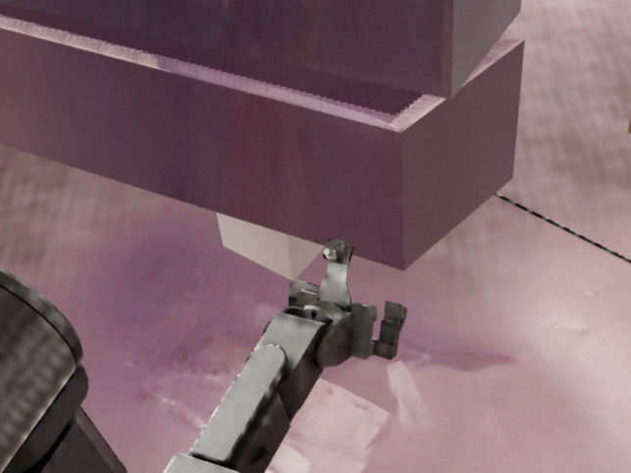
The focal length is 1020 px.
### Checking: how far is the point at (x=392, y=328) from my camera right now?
1197 mm

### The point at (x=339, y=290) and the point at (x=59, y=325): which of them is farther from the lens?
the point at (x=339, y=290)

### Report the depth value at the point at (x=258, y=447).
1040 mm

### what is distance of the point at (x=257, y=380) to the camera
1063 mm

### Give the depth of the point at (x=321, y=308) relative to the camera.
1158 mm

